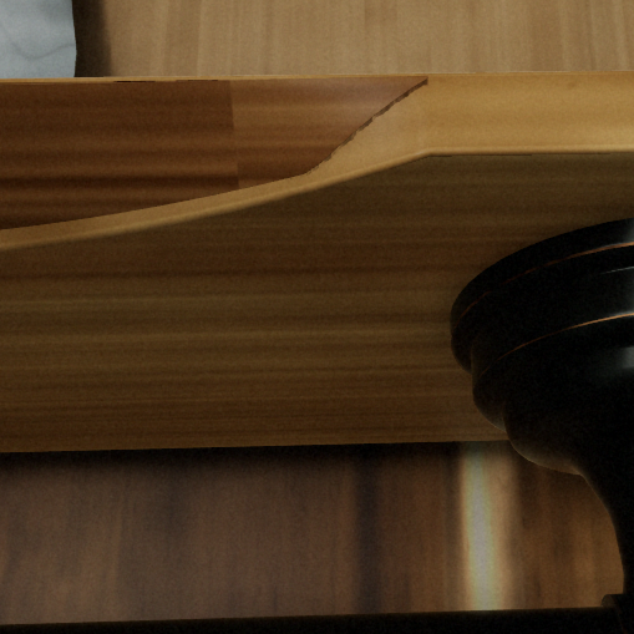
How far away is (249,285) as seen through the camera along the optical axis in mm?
137

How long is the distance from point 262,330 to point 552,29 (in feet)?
0.351

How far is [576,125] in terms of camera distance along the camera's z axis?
0.358 feet

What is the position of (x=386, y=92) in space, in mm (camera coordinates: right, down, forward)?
(7, -22, 112)

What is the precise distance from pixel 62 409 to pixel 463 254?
3.06 inches

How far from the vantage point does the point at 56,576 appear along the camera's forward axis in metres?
0.219

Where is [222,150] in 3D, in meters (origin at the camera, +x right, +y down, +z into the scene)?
(-0.010, -0.017, 0.117)

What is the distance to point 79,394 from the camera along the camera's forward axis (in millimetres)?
172

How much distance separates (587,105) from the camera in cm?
11.0

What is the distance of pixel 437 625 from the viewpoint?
0.401 feet

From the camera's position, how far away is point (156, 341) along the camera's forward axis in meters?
0.153

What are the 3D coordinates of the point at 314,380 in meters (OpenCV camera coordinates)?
(0.000, 0.009, 0.166)

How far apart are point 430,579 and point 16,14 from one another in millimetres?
129

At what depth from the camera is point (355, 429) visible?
0.186 meters

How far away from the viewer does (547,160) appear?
0.109 meters
